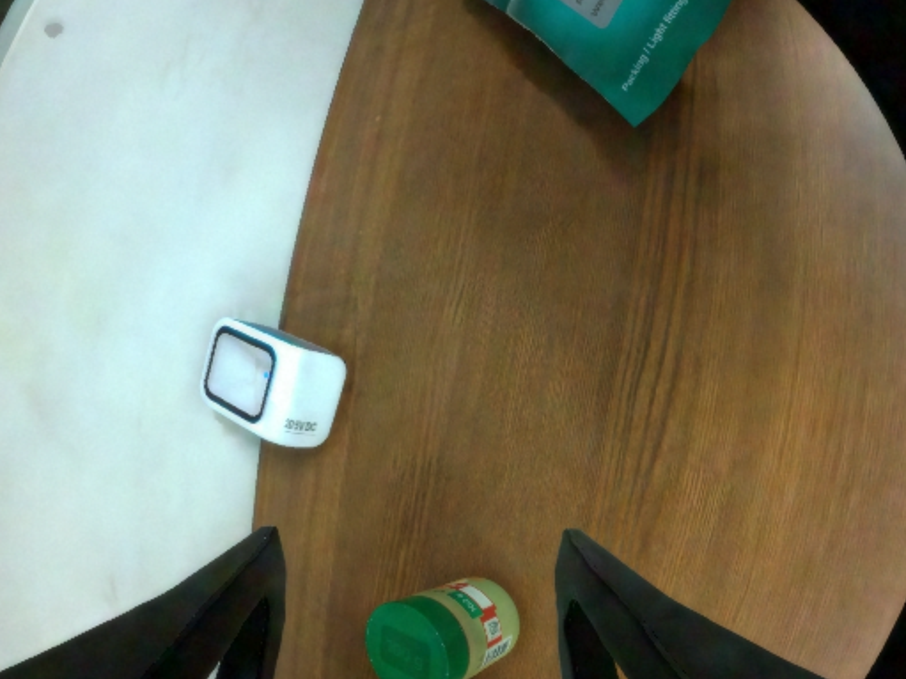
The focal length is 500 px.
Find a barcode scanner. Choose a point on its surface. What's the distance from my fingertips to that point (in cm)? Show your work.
Where the fingertips would meet: pixel (419, 556), depth ≈ 9.8 cm
Barcode scanner: pixel (249, 376), depth ≈ 46.4 cm
Ahead = object depth - fingertip depth = 46.4 - 9.8 = 36.6 cm
Right of the fingertips ≈ -19.5 cm
Down from the fingertips ≈ -1.3 cm
Total distance = √(ahead² + right² + down²) = √(36.6² + (-19.5)² + (-1.3)²) = 41.5 cm
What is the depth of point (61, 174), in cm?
32.6
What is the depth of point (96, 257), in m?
0.37
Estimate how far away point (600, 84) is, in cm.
29.2
